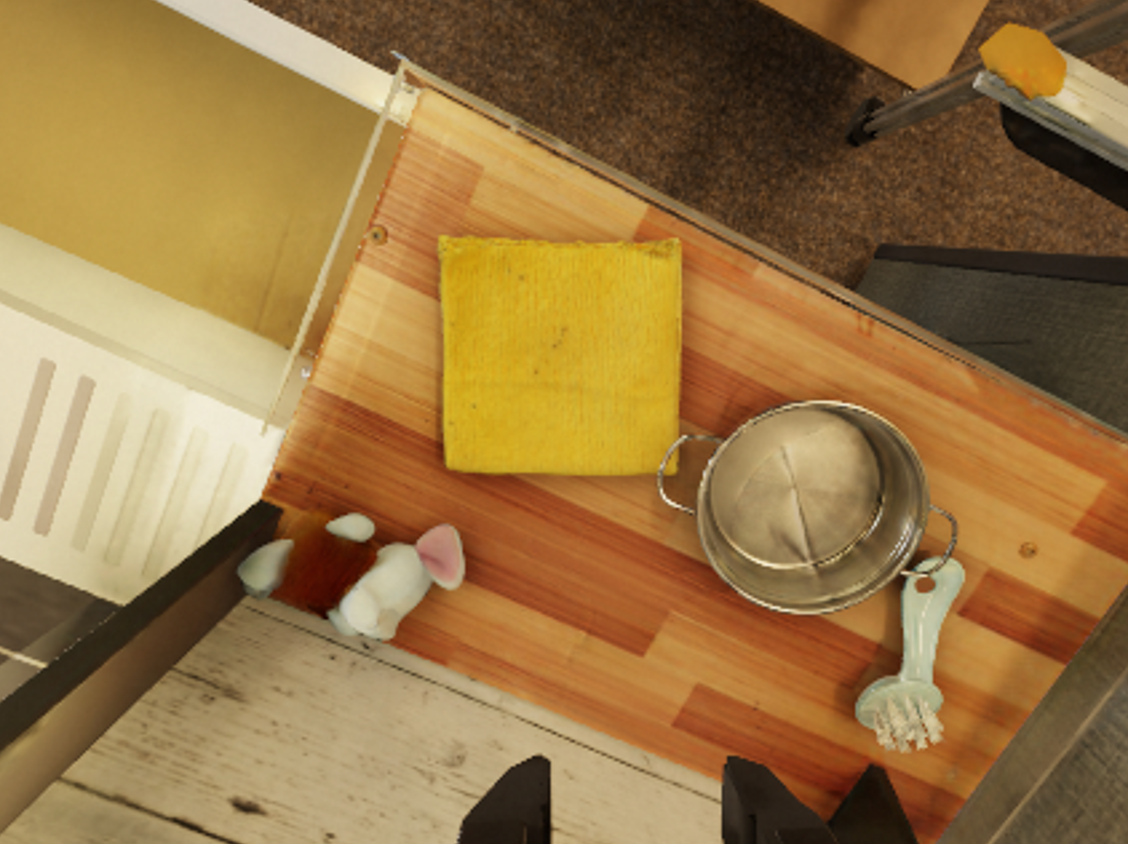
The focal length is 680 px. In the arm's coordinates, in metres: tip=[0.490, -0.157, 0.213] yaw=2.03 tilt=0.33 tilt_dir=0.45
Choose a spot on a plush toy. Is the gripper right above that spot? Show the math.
Plush toy: pixel (370, 599)
Spot straight below the gripper: (621, 553)
Error right in the picture ≈ -0.109 m
Error up in the picture ≈ -0.005 m
Picture right, in the arm's axes = (cos(yaw), sin(yaw)) = (cos(2.03), sin(2.03)) = (-0.443, 0.896)
Picture up, in the arm's axes = (-sin(yaw), cos(yaw)) = (-0.896, -0.443)
Move = error right × picture right + error up × picture up = -0.109 × (-0.443, 0.896) + (-0.005) × (-0.896, -0.443) = (0.053, -0.095) m
Target = tip + move = (0.490, -0.157) + (0.053, -0.095) = (0.543, -0.252) m
Length of the move = √(0.053² + (-0.095)²) = 0.109 m
Lined up (within 0.02 m)? 0.109 ≥ 0.02, so no
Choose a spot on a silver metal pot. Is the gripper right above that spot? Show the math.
Silver metal pot: pixel (837, 506)
Spot straight below the gripper: (621, 553)
Error right in the picture ≈ 0.101 m
Error up in the picture ≈ 0.025 m
Picture right, in the arm's axes = (cos(yaw), sin(yaw)) = (cos(2.03), sin(2.03)) = (-0.443, 0.896)
Picture up, in the arm's axes = (-sin(yaw), cos(yaw)) = (-0.896, -0.443)
Move = error right × picture right + error up × picture up = 0.101 × (-0.443, 0.896) + 0.025 × (-0.896, -0.443) = (-0.067, 0.079) m
Target = tip + move = (0.490, -0.157) + (-0.067, 0.079) = (0.423, -0.078) m
Length of the move = √((-0.067)² + 0.079²) = 0.104 m
Lined up (within 0.02 m)? 0.104 ≥ 0.02, so no
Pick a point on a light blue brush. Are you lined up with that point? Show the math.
Light blue brush: pixel (891, 703)
Spot straight below the gripper: (621, 553)
Error right in the picture ≈ 0.126 m
Error up in the picture ≈ -0.066 m
Picture right, in the arm's axes = (cos(yaw), sin(yaw)) = (cos(2.03), sin(2.03)) = (-0.443, 0.896)
Picture up, in the arm's axes = (-sin(yaw), cos(yaw)) = (-0.896, -0.443)
Move = error right × picture right + error up × picture up = 0.126 × (-0.443, 0.896) + (-0.066) × (-0.896, -0.443) = (0.003, 0.142) m
Target = tip + move = (0.490, -0.157) + (0.003, 0.142) = (0.493, -0.015) m
Length of the move = √(0.003² + 0.142²) = 0.142 m
Lined up (within 0.02 m)? 0.142 ≥ 0.02, so no
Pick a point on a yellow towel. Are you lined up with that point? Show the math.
Yellow towel: pixel (514, 372)
Spot straight below the gripper: (621, 553)
Error right in the picture ≈ -0.046 m
Error up in the picture ≈ 0.091 m
Picture right, in the arm's axes = (cos(yaw), sin(yaw)) = (cos(2.03), sin(2.03)) = (-0.443, 0.896)
Picture up, in the arm's axes = (-sin(yaw), cos(yaw)) = (-0.896, -0.443)
Move = error right × picture right + error up × picture up = -0.046 × (-0.443, 0.896) + 0.091 × (-0.896, -0.443) = (-0.061, -0.082) m
Target = tip + move = (0.490, -0.157) + (-0.061, -0.082) = (0.429, -0.239) m
Length of the move = √((-0.061)² + (-0.082)²) = 0.102 m
Lined up (within 0.02 m)? 0.102 ≥ 0.02, so no
